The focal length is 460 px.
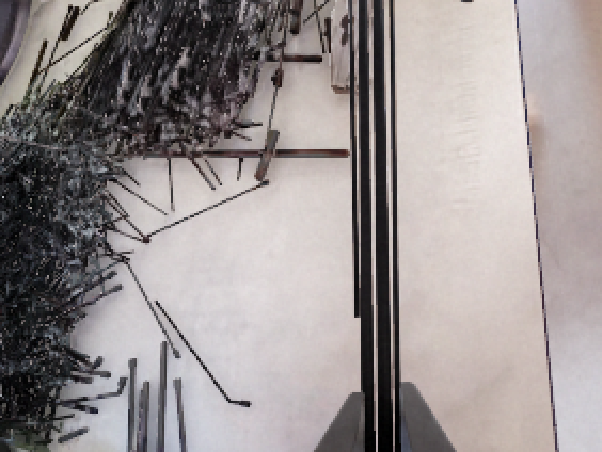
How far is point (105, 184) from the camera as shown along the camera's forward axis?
316 millimetres

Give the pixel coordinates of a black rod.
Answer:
(393,380)

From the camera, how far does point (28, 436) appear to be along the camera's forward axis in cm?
27.2

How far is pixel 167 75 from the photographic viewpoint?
30.3 cm

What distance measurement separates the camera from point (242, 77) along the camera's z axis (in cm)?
27.5

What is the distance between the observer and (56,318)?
11.48 inches

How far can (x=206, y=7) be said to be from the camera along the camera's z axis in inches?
11.70

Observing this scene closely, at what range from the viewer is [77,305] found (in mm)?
290
